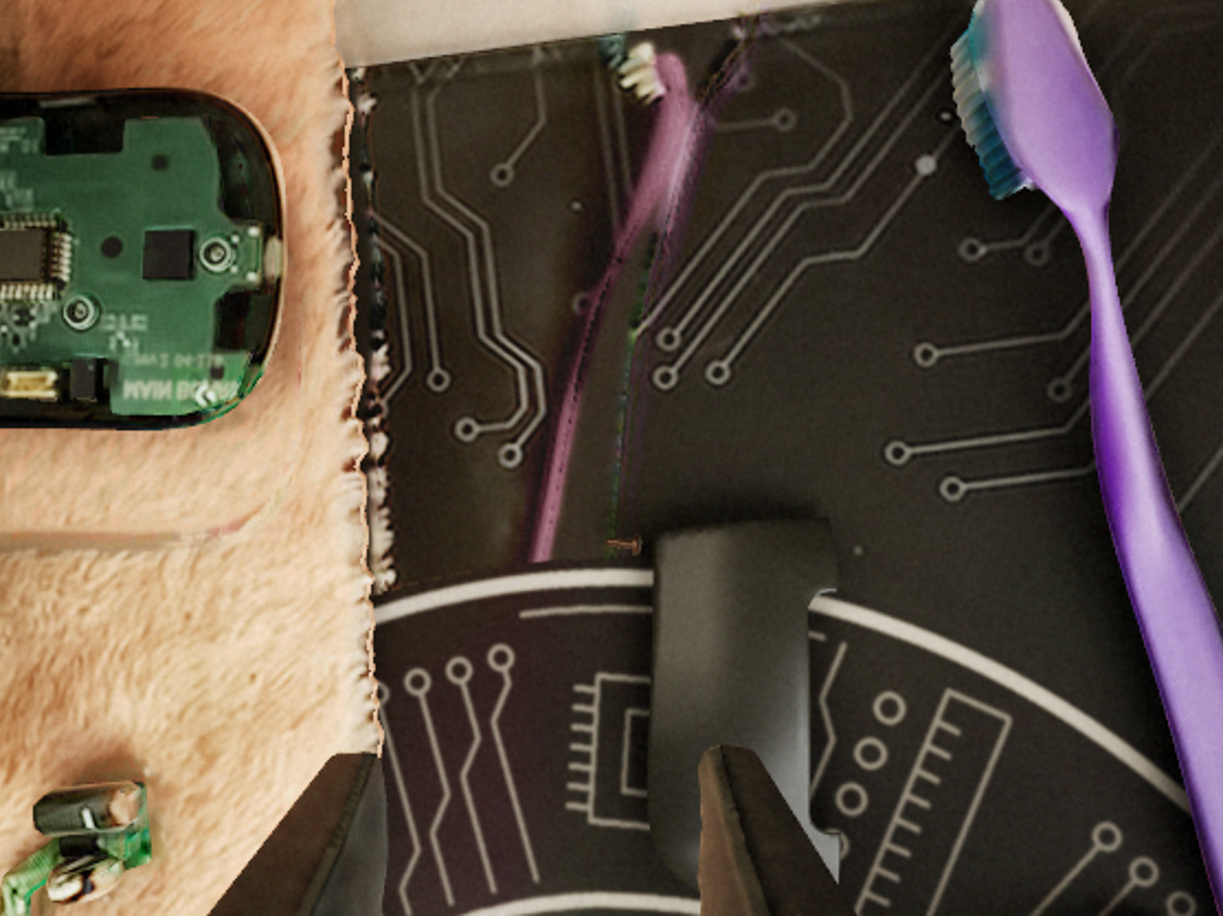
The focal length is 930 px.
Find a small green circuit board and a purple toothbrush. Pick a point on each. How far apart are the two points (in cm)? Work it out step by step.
Small green circuit board: pixel (82, 824), depth ≈ 13.7 cm
Purple toothbrush: pixel (1041, 135), depth ≈ 13.1 cm
Offset in the image plane ≈ 17.1 cm
Depth offset = 13.7 - 13.1 = 0.6 cm
Straight-line distance = sqrt(offset in the image plane^2 + depth offset^2) = sqrt(17.1^2 + 0.6^2) = 17.1 cm
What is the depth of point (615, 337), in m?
0.151
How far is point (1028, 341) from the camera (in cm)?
14.6
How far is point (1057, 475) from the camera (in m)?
0.144
